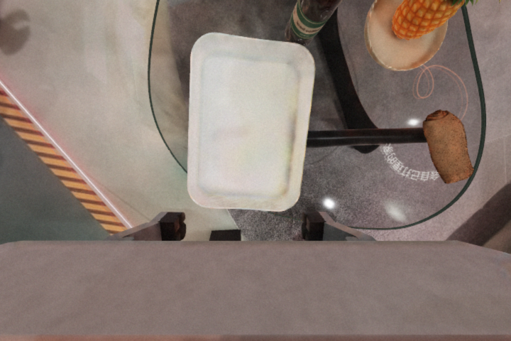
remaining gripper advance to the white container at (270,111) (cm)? approx. 37.6cm
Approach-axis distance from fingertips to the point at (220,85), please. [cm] approx. 37.0cm
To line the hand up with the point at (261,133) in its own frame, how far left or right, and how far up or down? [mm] right 27mm, up 45mm
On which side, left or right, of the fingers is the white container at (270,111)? right
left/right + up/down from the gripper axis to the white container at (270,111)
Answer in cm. right 4.9cm, up 9.6cm
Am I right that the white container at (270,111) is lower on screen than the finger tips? no
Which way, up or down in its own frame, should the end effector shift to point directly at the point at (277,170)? down
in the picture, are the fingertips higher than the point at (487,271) yes
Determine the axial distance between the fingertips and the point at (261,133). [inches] approx. 14.6in
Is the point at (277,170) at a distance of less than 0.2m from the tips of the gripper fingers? no
